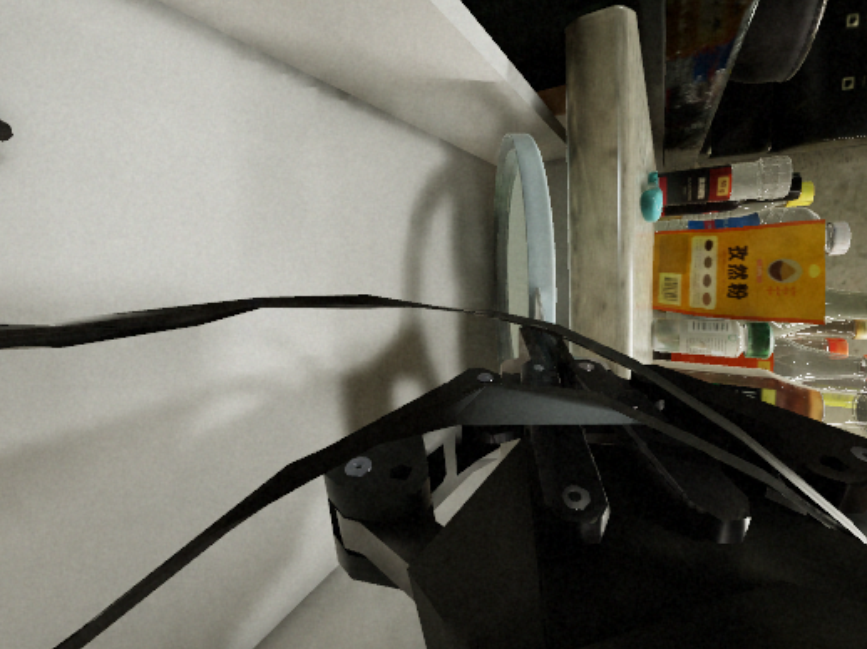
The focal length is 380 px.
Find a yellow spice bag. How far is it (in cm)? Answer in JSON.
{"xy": [789, 258], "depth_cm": 42.5}
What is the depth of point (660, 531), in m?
0.07
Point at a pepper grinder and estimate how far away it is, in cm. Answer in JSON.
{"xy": [732, 181], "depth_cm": 44.8}
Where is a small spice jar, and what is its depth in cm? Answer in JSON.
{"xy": [688, 335], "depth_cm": 42.5}
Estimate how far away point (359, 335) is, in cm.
20.0
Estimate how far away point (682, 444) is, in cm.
8.0
